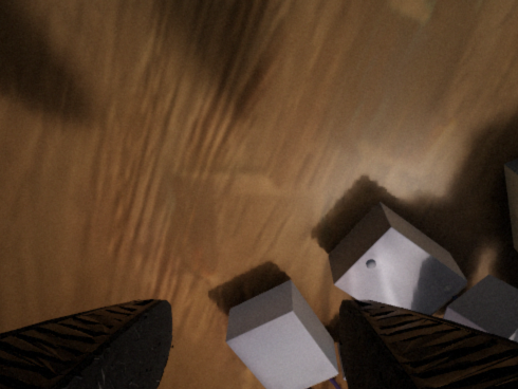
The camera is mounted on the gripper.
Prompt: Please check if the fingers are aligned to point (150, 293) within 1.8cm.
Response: No

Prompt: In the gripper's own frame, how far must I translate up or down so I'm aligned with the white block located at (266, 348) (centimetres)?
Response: You'd move 3cm down.

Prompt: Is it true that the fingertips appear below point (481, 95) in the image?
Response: Yes.

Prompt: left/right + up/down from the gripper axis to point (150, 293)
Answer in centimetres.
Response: Go 4cm left and 2cm down.

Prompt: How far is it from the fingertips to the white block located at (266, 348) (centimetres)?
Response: My estimate: 5cm.

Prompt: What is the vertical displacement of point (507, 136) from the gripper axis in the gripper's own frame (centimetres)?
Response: Point (507, 136) is 3cm up.

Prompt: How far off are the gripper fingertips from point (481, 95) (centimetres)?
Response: 9cm away.

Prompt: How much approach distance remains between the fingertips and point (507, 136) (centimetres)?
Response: Approximately 4cm.

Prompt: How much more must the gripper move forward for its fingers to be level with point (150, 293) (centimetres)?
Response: 6cm.

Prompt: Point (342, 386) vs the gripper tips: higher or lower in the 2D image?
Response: In the 2D image, point (342, 386) appears lower than the gripper tips.

